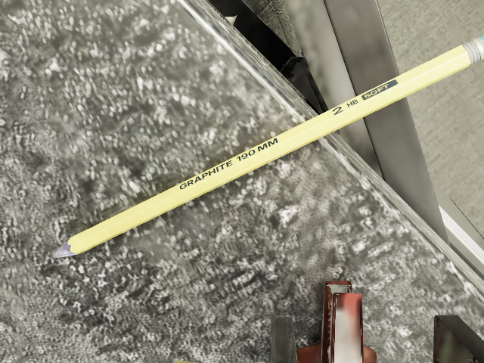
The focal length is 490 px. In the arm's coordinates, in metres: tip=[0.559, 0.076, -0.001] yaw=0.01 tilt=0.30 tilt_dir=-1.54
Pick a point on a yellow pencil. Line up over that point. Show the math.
Yellow pencil: at (339, 113)
Going straight down, the gripper lands at: (350, 301)
Error right in the picture ≈ -0.004 m
Error up in the picture ≈ 0.069 m
Picture right, in the arm's axes = (cos(yaw), sin(yaw)) = (cos(0.01), sin(0.01)) = (1.000, 0.010)
Picture up, in the arm's axes = (-sin(yaw), cos(yaw)) = (-0.010, 1.000)
Move = error right * picture right + error up * picture up = -0.004 * (1.000, 0.010) + 0.069 * (-0.010, 1.000) = (-0.005, 0.069) m
Goal = tip + move = (0.559, 0.076) + (-0.005, 0.069) = (0.554, 0.145) m
Distance to move = sqrt((-0.005)^2 + 0.069^2) = 0.069 m
Lined up to begin with (within 0.02 m)? 0.069 >= 0.02, so no
